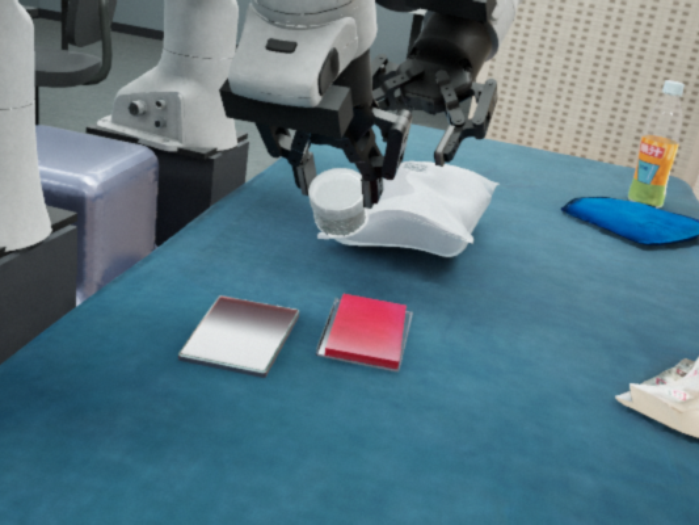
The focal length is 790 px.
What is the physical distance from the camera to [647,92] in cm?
182.0

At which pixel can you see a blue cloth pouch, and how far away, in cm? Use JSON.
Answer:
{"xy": [619, 217], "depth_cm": 117.6}

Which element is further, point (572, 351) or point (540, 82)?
point (540, 82)

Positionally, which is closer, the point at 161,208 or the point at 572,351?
the point at 572,351

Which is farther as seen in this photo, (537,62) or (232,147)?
(537,62)

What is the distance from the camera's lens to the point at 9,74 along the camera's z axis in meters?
0.750

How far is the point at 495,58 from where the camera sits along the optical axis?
76.74 inches

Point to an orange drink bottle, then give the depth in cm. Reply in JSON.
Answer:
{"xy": [651, 184], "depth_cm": 129.9}

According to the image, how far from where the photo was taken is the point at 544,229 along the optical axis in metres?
1.128

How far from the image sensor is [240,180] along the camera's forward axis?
4.420ft

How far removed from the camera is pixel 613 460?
61.0cm

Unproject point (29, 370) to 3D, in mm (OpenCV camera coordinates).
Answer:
(-247, 83, 610)

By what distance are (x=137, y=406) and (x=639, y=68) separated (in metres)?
1.582

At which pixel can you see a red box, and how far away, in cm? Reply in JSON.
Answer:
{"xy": [387, 324], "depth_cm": 74.9}

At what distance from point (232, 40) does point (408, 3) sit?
48.4cm

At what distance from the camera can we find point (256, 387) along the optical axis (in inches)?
24.93

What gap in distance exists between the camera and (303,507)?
510 mm

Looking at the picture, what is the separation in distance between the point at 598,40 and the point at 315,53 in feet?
4.899

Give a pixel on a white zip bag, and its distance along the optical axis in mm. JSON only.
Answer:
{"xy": [451, 200], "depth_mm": 978}

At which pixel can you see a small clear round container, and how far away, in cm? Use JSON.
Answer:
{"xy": [342, 227], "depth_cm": 71.1}

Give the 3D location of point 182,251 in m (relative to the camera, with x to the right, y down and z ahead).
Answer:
(-0.183, -0.012, 0.865)

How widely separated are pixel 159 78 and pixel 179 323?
0.621 m
